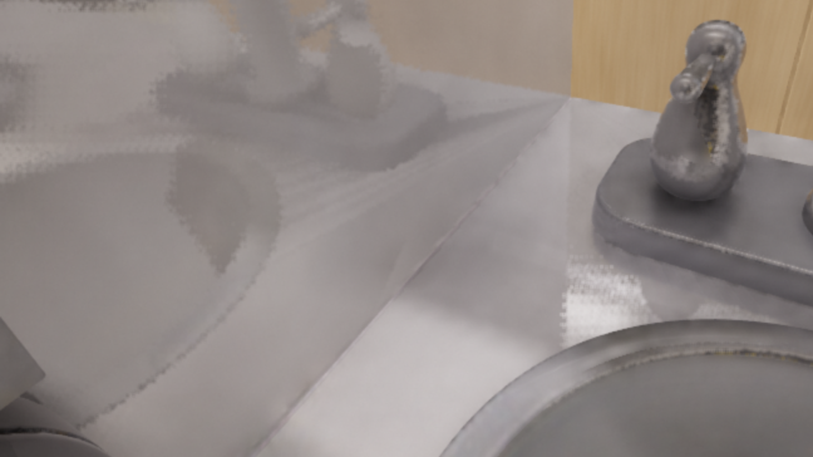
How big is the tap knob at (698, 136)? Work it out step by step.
Actual size ≈ 5.1 cm
Edges: (698, 25), (698, 200)
Size in the image = 200 - 25 = 175 px
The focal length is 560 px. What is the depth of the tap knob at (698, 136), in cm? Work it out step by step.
Depth = focal length · actual size / size in the image = 560 · 5.1 / 175 = 16.3 cm
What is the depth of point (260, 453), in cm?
12.6
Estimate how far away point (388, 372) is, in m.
0.14
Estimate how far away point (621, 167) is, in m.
0.19
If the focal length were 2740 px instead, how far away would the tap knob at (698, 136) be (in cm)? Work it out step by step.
Depth = focal length · actual size / size in the image = 2740 · 5.1 / 175 = 79.9 cm
